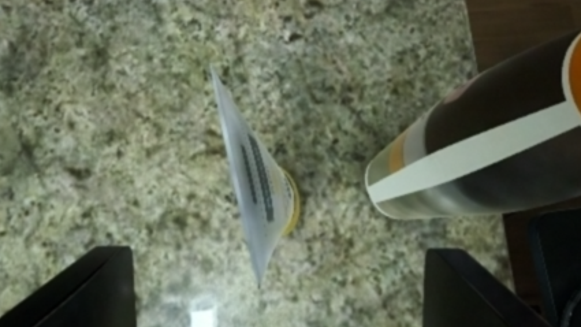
Looking at this photo, what's the depth of the dark grey container near (475,130)?
10.7 cm.

The white container near (254,167): less than 5 cm from camera?
No.

For this image, determine the depth of the point at (397,207).
20.3 cm.

What is the depth value of the point at (114,244)?
25.0 cm.

I'd like the distance from the camera to the point at (272,281).
24.5 cm.

The point at (294,241) is less than 38 cm from camera, true?
Yes.

Work out how far the white container near (254,167) is from the dark grey container near (475,130).
6.7 cm.

